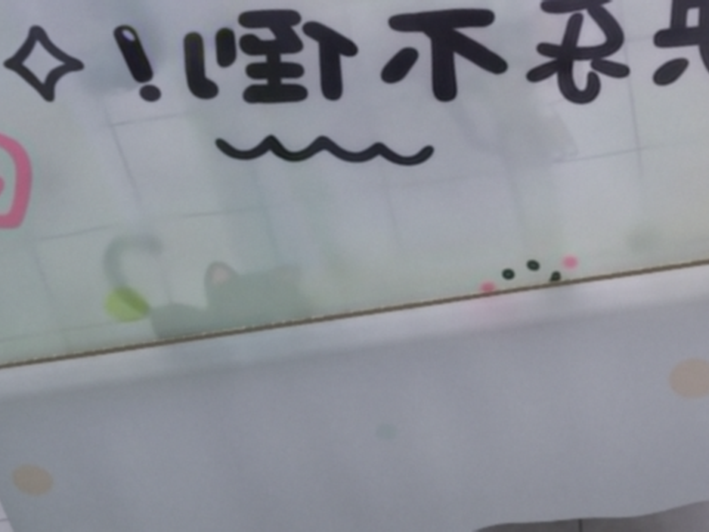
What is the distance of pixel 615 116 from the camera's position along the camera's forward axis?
5.316 ft

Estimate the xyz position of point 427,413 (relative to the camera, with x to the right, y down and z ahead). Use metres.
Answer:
(0.074, 0.148, 1.834)

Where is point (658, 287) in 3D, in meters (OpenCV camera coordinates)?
(0.289, 0.020, 1.732)

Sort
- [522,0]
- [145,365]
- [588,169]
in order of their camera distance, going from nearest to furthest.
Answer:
[522,0]
[588,169]
[145,365]

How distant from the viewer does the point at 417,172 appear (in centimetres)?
166.7

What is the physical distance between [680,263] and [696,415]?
0.595ft

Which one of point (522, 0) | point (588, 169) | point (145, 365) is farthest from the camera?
point (145, 365)

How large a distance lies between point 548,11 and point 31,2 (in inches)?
17.43

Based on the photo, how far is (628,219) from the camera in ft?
5.553

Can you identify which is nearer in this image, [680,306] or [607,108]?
[607,108]

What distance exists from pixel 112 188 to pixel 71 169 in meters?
0.043

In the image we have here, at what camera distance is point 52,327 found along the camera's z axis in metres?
1.804

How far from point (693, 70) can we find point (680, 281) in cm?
23.3

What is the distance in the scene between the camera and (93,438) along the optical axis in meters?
1.880

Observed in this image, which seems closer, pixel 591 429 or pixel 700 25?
pixel 700 25

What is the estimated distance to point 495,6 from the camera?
1551 mm

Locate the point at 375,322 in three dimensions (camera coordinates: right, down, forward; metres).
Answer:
(0.021, 0.056, 1.779)

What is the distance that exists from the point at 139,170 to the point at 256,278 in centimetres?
16.3

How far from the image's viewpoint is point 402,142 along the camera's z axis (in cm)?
164.7

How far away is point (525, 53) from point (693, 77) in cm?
15.1

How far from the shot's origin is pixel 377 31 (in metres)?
1.574

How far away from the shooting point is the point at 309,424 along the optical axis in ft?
6.093

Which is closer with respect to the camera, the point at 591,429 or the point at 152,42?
the point at 152,42
